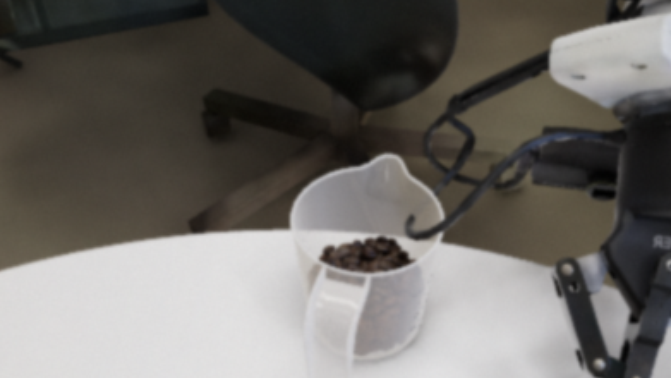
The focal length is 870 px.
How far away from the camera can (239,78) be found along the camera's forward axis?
1958mm

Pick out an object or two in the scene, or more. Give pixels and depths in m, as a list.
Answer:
- beans (388, 260): 0.504 m
- clear plastic container (380, 207): 0.509 m

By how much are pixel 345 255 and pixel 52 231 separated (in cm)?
122.0

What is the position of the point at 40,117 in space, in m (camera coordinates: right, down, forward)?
(-0.616, -0.148, 1.858)

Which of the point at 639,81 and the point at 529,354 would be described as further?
the point at 529,354

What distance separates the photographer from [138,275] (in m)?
0.55

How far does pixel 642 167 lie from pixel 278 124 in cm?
126.8

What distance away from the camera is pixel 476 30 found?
2.10 m

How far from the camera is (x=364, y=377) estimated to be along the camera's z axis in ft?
1.61

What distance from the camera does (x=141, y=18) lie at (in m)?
2.09

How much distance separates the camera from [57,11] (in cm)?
209.5

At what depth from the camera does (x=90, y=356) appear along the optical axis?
19.84 inches

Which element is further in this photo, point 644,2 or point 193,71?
point 193,71

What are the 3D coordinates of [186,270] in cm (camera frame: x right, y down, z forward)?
(-9.4, 5.2, 55.2)

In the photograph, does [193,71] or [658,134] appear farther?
[193,71]

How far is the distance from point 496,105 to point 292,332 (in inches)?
56.71

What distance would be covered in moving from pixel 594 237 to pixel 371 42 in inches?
25.76

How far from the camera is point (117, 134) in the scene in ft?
5.95
